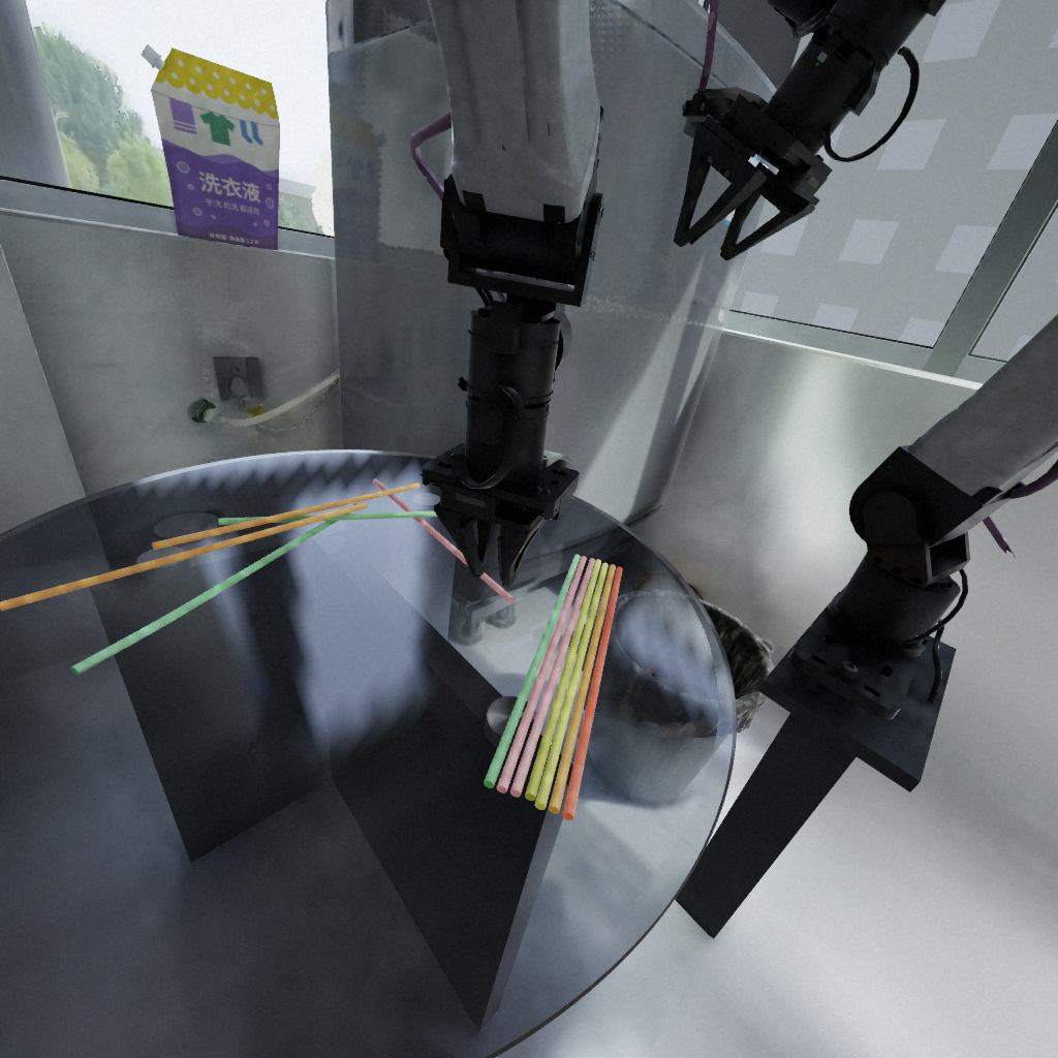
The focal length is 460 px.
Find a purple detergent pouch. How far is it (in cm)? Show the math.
Location: (223, 112)
Endpoints: (164, 157), (279, 133)
Size in the image = √((279 - 164)² + (157 - 133)²) = 117 px
Real size ≈ 21.3 cm
Distance = focal length · real size / size in the image = 460 · 21.3 / 117 = 83.7 cm
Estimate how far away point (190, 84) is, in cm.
80.7
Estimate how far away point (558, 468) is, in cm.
35.6
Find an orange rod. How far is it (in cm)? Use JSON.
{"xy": [368, 496], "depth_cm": 50.0}
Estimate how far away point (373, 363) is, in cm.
92.4
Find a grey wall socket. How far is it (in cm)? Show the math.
Location: (247, 374)
Endpoints: (237, 356), (240, 398)
Size in the image = √((240 - 237)² + (398 - 356)²) = 42 px
Real size ≈ 8.7 cm
Distance = focal length · real size / size in the image = 460 · 8.7 / 42 = 95.3 cm
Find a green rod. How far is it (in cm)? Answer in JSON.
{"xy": [526, 687], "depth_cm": 31.4}
